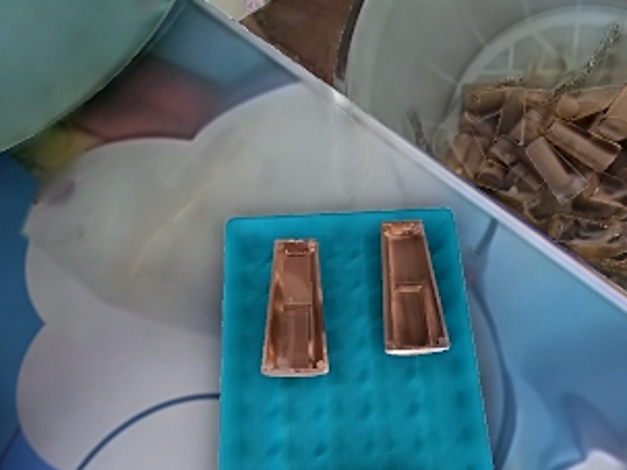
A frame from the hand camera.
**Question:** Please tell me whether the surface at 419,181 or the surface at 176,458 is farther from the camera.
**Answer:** The surface at 419,181

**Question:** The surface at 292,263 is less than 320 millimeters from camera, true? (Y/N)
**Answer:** Y

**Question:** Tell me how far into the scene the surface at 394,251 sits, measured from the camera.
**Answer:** ~165 millimeters

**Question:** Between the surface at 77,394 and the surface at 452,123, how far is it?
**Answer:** ~335 millimeters

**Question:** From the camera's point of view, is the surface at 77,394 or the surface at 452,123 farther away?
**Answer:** The surface at 452,123

